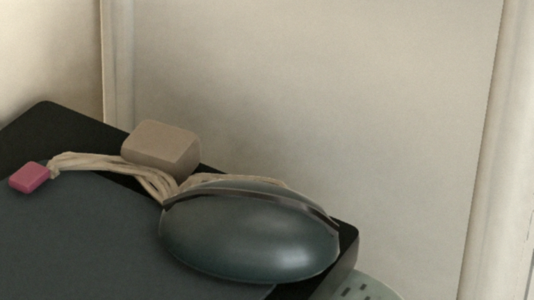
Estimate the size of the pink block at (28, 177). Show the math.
Real size ≈ 2.1 cm
Edges: (15, 188), (43, 165)
Size in the image = √((43 - 15)² + (188 - 165)²) = 36 px
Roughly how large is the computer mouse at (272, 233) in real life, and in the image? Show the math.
Real size ≈ 9.7 cm
Edges: (159, 220), (339, 242)
Size in the image = √((339 - 159)² + (242 - 220)²) = 181 px
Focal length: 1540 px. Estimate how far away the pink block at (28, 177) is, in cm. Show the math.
Depth = focal length × real size / size in the image = 1540 × 2.1 / 36 = 89.8 cm
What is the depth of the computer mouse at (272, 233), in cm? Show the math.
Depth = focal length × real size / size in the image = 1540 × 9.7 / 181 = 82.5 cm
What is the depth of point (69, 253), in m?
0.834
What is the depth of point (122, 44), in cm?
96.8
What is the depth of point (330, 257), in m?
0.824
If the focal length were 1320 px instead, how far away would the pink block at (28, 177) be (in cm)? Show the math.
Depth = focal length × real size / size in the image = 1320 × 2.1 / 36 = 77.0 cm
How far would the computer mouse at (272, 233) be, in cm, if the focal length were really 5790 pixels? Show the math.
Depth = focal length × real size / size in the image = 5790 × 9.7 / 181 = 310.3 cm
